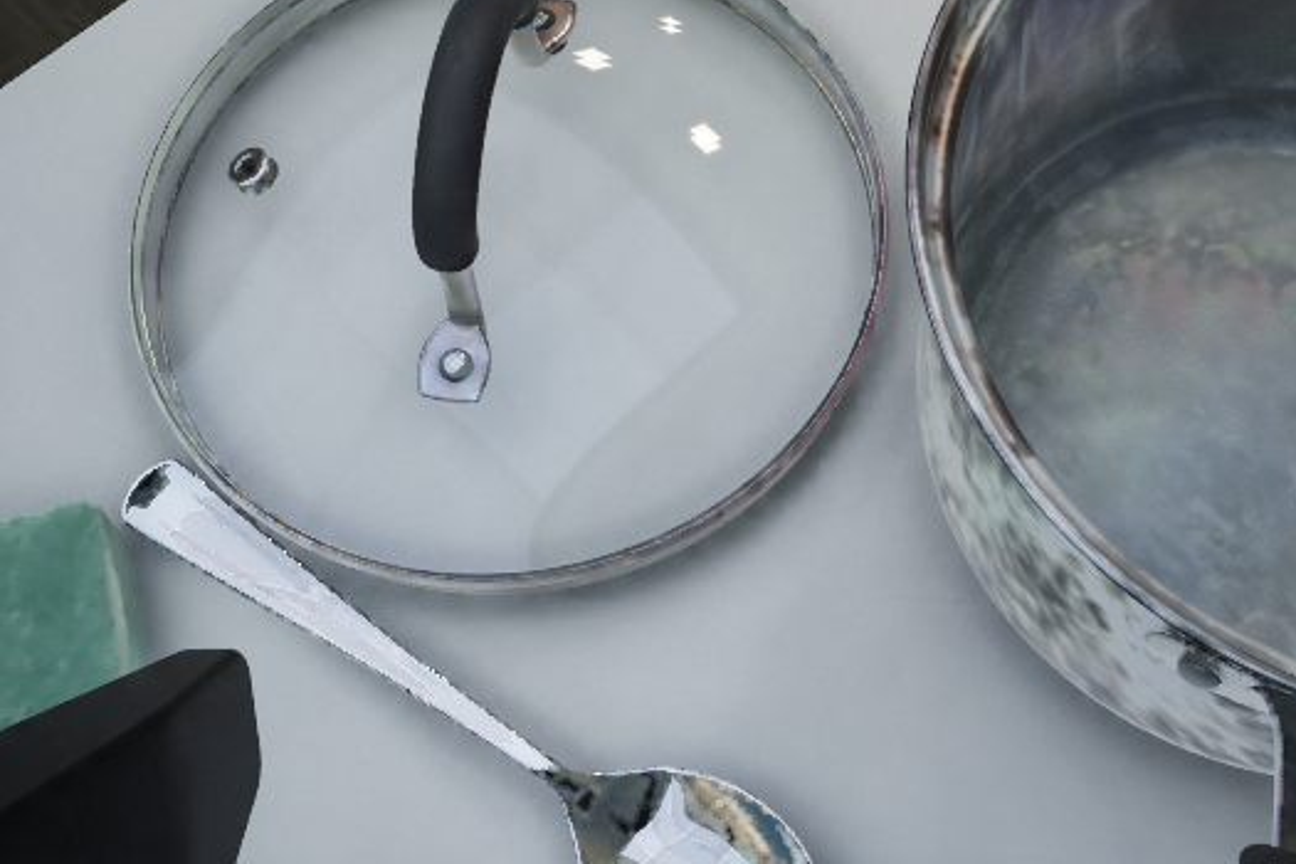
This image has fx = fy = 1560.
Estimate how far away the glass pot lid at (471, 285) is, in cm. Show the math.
Real size ≈ 16.3 cm
Edge pixels: (128, 285), (886, 285)
Size in the image = 886 − 128 = 758 px
Distance from the camera = focal length × real size ÷ size in the image = 1560 × 16.3 ÷ 758 = 33.5 cm
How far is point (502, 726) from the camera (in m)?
0.303
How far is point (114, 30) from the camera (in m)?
0.378
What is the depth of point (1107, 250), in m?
0.348
